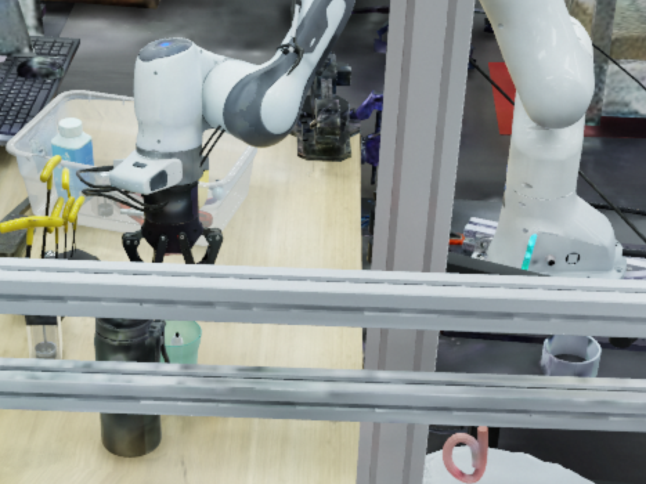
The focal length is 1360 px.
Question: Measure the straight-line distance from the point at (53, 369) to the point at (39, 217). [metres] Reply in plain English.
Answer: Roughly 0.83 meters.

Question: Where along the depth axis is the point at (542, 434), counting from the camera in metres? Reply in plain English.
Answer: The point at (542, 434) sits about 3.10 meters away.

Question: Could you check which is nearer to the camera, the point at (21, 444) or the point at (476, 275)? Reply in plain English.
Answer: The point at (476, 275).

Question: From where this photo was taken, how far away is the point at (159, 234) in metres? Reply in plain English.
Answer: About 1.83 meters.

